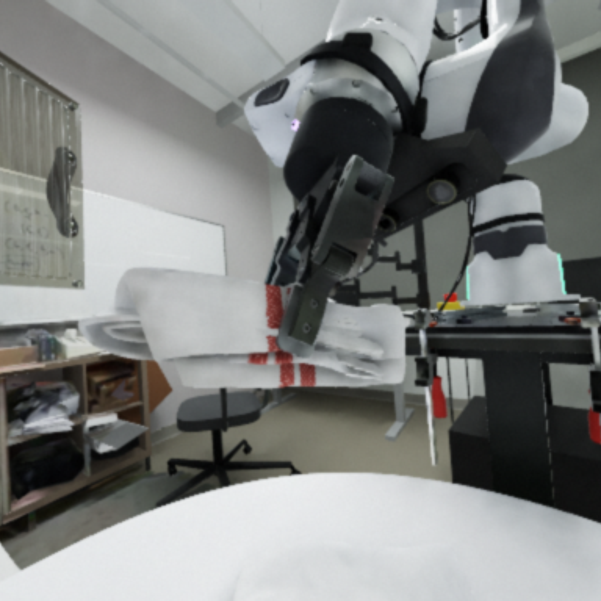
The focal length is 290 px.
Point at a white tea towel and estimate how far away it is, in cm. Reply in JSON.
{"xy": [215, 310], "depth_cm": 14.8}
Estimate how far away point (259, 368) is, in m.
0.161
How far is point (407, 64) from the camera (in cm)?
20.3
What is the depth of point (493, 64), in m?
0.227
